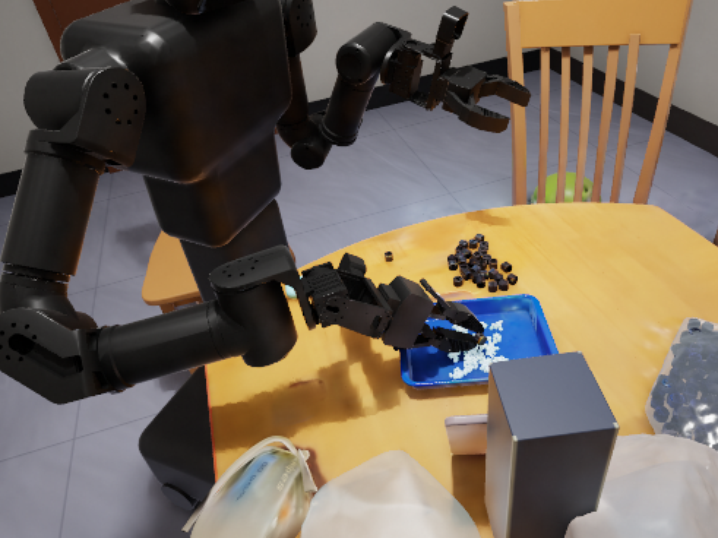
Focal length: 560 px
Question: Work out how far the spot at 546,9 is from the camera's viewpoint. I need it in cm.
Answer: The image puts the spot at 546,9 at a depth of 137.4 centimetres.

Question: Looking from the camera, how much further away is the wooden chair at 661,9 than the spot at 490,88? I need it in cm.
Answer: The wooden chair at 661,9 is more remote from the camera than the spot at 490,88 by 28.6 centimetres.

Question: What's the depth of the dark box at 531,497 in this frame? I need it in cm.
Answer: Measured from the camera, the dark box at 531,497 is 48.7 centimetres away.

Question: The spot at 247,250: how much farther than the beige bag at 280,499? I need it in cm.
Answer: The depth gap between the beige bag at 280,499 and the farther spot at 247,250 is 41.9 centimetres.

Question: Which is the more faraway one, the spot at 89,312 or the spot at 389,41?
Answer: Between the spot at 389,41 and the spot at 89,312, the one that lies farther from the camera is the spot at 89,312.

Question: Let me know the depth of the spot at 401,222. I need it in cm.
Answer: Seen from the camera, the spot at 401,222 lies at a depth of 246.4 centimetres.

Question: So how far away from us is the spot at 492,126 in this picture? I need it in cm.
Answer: The spot at 492,126 lies at roughly 93.5 centimetres from the camera.

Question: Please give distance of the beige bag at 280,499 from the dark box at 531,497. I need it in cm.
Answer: The estimated distance from the dark box at 531,497 to the beige bag at 280,499 is 28.2 centimetres.

